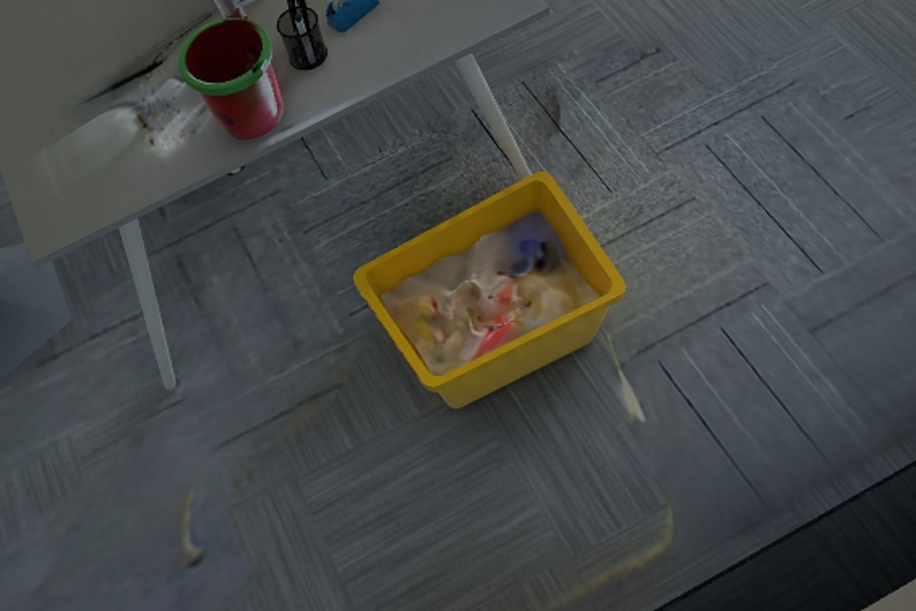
how wide the yellow storage crate is?
Answer: 1.8 ft
How far away does the black mesh pen holder sit from the point where this was shot?
Answer: 6.2 ft
